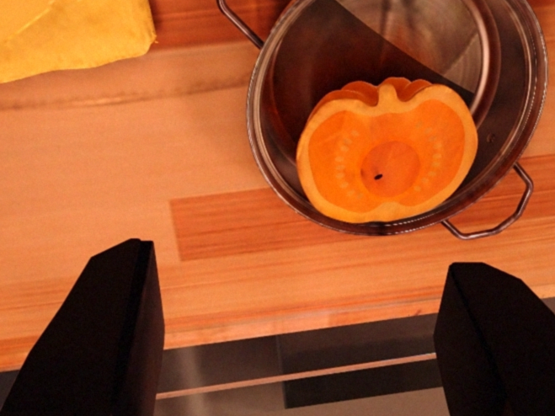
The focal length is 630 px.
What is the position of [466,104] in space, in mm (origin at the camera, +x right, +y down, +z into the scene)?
(72, -39, 241)

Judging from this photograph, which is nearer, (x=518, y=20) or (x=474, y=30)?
(x=518, y=20)

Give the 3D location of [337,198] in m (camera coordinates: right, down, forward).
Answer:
(0.021, -0.003, 0.219)

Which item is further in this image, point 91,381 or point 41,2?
point 41,2

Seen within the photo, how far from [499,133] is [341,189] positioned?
0.204 feet

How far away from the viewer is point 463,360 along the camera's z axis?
0.104 meters

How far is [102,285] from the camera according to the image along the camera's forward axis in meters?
0.103

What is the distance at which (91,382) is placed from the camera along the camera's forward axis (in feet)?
0.285

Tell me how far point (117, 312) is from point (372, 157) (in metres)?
0.133

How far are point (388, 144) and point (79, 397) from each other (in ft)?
0.492

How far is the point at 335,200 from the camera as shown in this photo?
0.719 feet

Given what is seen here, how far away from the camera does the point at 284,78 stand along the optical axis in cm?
22.8

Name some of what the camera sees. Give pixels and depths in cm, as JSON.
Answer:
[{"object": "orange pumpkin", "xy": [403, 138], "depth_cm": 21.2}]

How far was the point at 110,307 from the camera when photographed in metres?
0.099

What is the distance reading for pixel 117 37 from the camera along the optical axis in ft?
0.680

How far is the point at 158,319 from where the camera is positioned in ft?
0.383

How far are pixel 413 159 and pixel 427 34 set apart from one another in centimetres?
4.6

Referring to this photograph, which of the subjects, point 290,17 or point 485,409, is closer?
point 485,409
